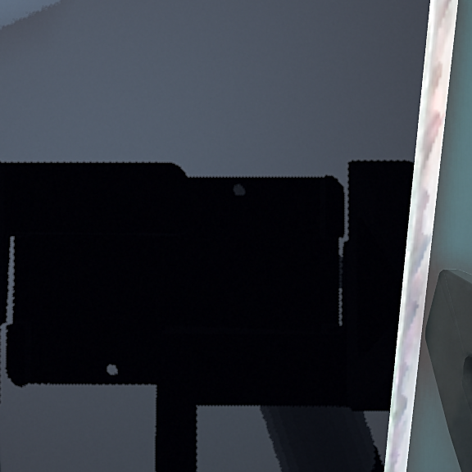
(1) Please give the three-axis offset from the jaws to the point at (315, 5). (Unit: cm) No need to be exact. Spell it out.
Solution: Right: two centimetres / up: four centimetres / forward: one centimetre
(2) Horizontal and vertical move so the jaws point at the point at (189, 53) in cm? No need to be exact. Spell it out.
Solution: Right: zero centimetres / up: four centimetres
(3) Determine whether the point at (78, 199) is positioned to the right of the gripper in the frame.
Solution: No
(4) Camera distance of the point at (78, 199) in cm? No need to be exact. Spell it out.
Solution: Eleven centimetres
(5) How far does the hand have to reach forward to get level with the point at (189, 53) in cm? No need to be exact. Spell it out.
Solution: One centimetre
